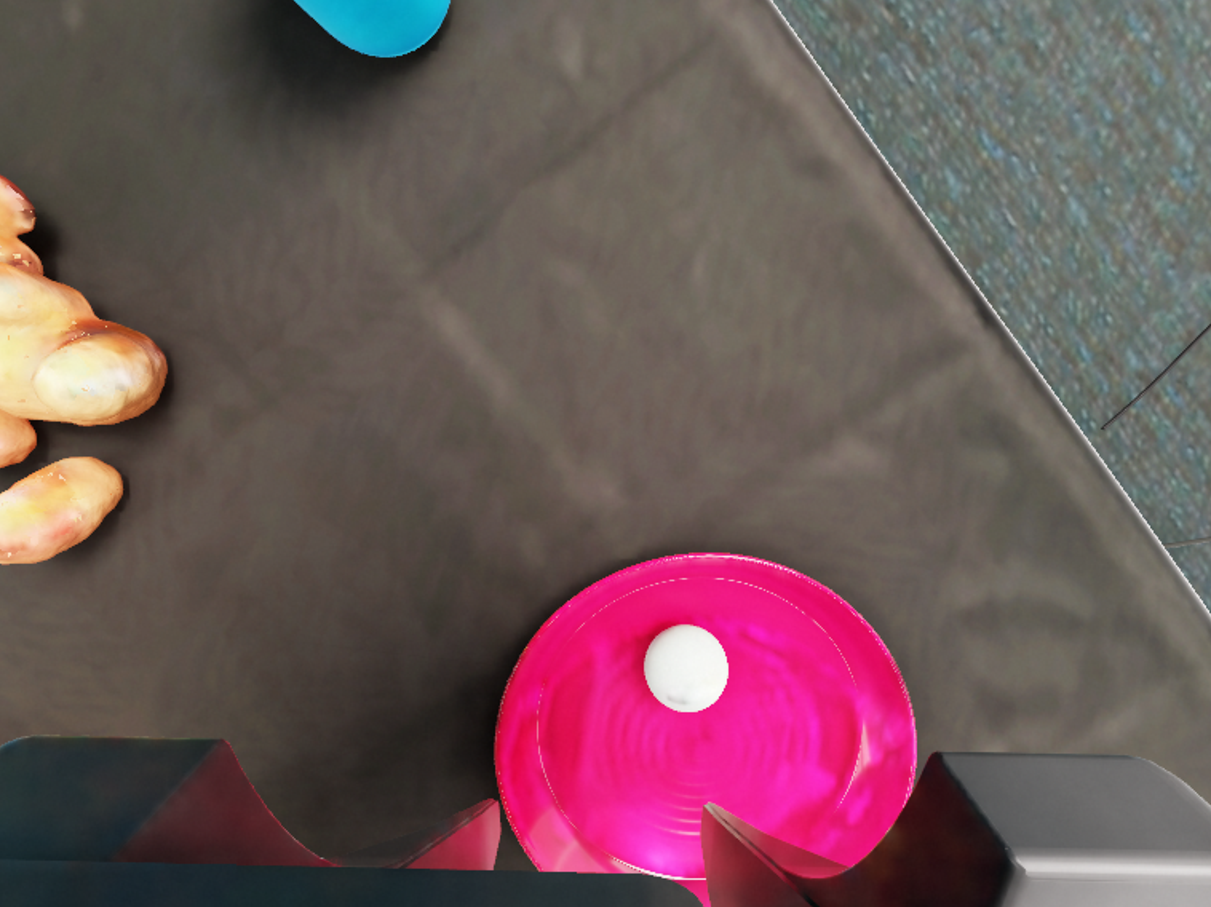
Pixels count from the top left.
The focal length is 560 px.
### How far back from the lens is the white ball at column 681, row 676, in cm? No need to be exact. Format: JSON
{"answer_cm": 23}

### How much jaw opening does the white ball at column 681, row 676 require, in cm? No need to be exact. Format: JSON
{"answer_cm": 3}

